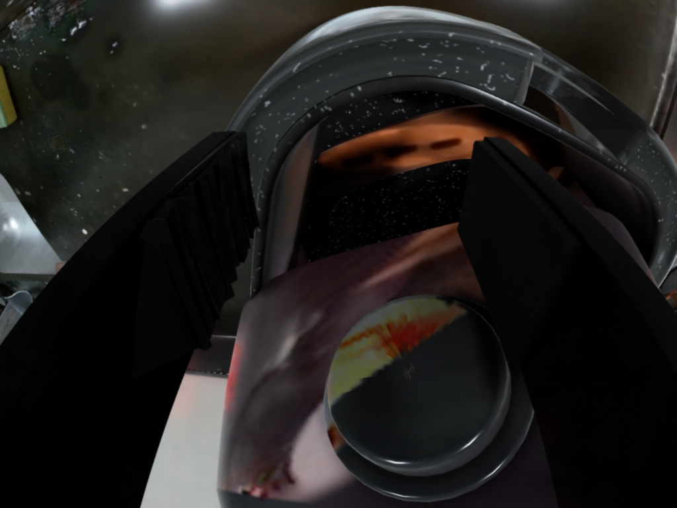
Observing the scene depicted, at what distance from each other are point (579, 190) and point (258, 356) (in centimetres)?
23.3

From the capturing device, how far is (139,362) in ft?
0.129

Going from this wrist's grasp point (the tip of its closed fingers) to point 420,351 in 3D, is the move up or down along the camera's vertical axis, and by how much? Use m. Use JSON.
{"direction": "down", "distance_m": 0.043}

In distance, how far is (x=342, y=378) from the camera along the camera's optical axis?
0.277 ft

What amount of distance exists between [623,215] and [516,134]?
0.098m

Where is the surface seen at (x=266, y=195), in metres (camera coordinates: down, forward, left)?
(-0.023, 0.126, 0.028)

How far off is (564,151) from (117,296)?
0.271 meters

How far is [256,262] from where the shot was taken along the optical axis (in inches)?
5.96

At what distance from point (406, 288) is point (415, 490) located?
0.070 metres

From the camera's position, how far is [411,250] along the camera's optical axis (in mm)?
131

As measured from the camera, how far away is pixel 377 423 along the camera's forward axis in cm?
7.3

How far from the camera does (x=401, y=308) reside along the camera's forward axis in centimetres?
9.1

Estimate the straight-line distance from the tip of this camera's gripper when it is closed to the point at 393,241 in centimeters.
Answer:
6.0

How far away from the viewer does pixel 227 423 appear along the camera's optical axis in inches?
5.05

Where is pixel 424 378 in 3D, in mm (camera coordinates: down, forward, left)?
(30, 74, -21)

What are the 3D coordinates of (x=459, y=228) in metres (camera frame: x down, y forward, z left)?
(-0.007, 0.087, -0.033)

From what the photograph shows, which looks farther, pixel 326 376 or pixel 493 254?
pixel 326 376

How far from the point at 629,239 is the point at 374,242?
0.211 meters

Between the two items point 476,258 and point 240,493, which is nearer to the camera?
point 476,258

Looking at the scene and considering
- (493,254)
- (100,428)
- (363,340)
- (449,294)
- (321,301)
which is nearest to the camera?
(100,428)

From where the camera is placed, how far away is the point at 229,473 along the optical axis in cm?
10.9

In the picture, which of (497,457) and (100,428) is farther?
(497,457)

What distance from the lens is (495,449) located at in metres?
0.070

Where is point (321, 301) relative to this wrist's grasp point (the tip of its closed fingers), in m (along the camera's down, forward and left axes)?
(0.038, 0.052, 0.012)

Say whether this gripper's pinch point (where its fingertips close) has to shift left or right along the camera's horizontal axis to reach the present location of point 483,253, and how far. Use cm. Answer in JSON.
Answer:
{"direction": "right", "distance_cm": 2.7}

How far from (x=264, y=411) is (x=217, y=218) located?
0.278 feet

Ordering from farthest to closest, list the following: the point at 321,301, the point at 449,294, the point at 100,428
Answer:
the point at 321,301 → the point at 449,294 → the point at 100,428
